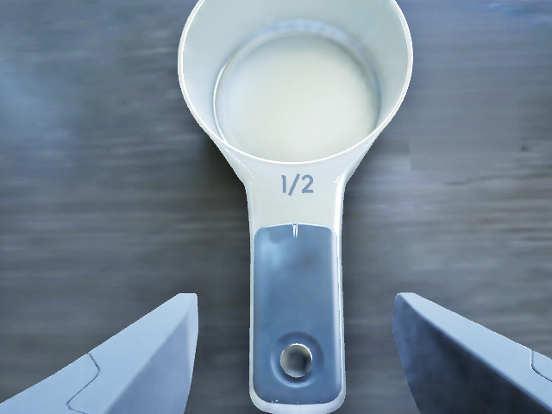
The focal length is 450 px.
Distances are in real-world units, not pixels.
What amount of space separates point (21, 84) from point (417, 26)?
161 mm

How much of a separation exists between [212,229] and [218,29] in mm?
72

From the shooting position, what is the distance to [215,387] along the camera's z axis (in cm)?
15.4

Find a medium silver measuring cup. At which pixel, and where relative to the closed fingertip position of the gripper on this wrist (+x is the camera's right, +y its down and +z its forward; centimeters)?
(329, 82), offset (1.5, -7.4, 6.4)

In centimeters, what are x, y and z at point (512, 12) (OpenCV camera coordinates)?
(9.3, -7.6, 17.5)

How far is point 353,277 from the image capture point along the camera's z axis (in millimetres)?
158

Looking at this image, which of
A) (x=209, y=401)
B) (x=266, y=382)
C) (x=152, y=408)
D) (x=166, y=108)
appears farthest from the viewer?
(x=166, y=108)

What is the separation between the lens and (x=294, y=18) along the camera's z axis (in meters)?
0.175

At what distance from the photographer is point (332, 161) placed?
5.17 inches

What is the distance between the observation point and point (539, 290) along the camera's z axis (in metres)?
0.154

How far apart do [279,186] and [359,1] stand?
0.074 metres

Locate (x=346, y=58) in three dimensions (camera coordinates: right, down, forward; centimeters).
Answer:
(2.7, -5.8, 17.4)

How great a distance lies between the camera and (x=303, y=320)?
12.1 cm

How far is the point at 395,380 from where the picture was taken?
0.494ft

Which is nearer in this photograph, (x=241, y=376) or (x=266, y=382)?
(x=266, y=382)

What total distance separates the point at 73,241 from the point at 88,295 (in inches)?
0.84

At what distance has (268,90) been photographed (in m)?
0.173
